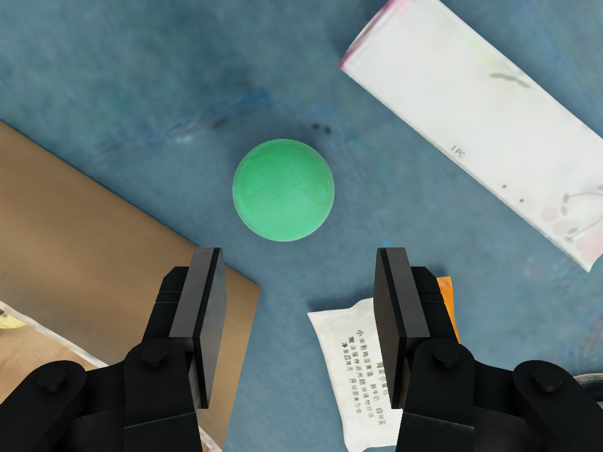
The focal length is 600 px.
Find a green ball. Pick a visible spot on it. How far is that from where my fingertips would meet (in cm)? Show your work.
Where the fingertips would meet: pixel (300, 286), depth ≈ 16.1 cm
Green ball: pixel (286, 180), depth ≈ 34.2 cm
Forward = object depth - fingertip depth = 34.2 - 16.1 = 18.1 cm
Right of the fingertips ≈ -0.8 cm
Down from the fingertips ≈ -4.2 cm
Distance = sqrt(forward^2 + right^2 + down^2) = sqrt(18.1^2 + (-0.8)^2 + (-4.2)^2) = 18.6 cm
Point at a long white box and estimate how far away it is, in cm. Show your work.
Position in the image: (406, 39)
Edge pixels: (461, 168), (533, 80)
Span in the image = sqrt((533 - 461)^2 + (168 - 80)^2) = 114 px
Real span ≈ 6.0 cm
Distance from the camera = focal length * real span / span in the image = 600 * 6.0 / 114 = 31.6 cm
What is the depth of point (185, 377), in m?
0.117
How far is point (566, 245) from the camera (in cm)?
35.6
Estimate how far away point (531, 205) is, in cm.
34.9
